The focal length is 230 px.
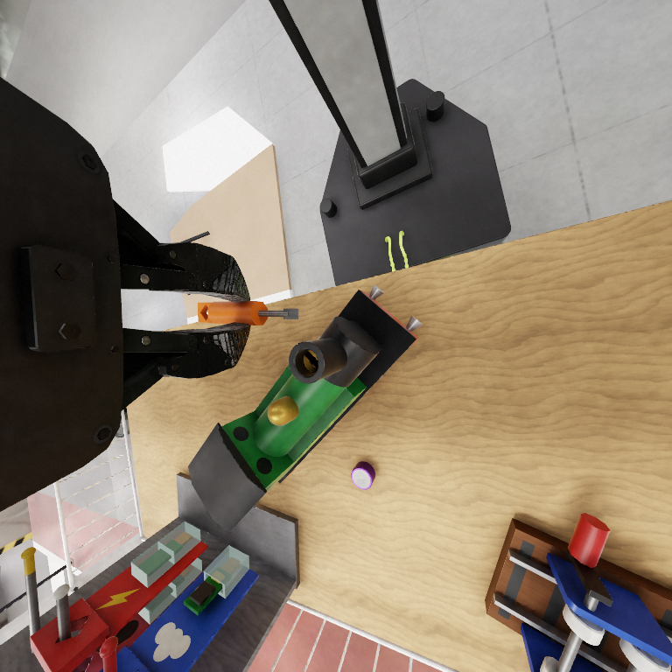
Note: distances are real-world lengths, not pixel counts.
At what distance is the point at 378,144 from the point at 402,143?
0.078 meters

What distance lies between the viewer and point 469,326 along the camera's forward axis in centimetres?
15.8

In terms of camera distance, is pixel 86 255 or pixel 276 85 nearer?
pixel 86 255

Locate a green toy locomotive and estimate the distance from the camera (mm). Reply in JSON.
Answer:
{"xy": [232, 482], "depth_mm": 130}

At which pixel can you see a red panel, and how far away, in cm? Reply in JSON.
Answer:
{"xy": [88, 614], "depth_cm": 16.2}

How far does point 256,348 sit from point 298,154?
4.744 feet

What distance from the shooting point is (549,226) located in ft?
2.783

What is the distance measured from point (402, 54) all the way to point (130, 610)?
172.5cm

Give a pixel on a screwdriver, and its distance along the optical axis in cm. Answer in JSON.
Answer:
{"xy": [256, 313], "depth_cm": 18.3}

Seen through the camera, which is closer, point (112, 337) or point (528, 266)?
point (112, 337)

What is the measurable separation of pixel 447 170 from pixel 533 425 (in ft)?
2.812

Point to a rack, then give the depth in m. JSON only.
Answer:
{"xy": [87, 576], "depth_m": 0.308}

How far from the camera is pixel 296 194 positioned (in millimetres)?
1298

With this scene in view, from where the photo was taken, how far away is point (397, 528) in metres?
0.187

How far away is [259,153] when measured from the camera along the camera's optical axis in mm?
1364

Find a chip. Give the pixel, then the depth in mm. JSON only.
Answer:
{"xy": [209, 592], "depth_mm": 170}

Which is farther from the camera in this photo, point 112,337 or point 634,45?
point 634,45

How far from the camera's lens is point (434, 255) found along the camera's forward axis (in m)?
0.767

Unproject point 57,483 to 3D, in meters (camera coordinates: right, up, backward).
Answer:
(-0.354, -0.187, -0.298)

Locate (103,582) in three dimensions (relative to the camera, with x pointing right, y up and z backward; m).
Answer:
(-0.224, -0.238, -0.227)

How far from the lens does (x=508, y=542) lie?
0.488 ft

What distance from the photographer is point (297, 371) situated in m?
0.102
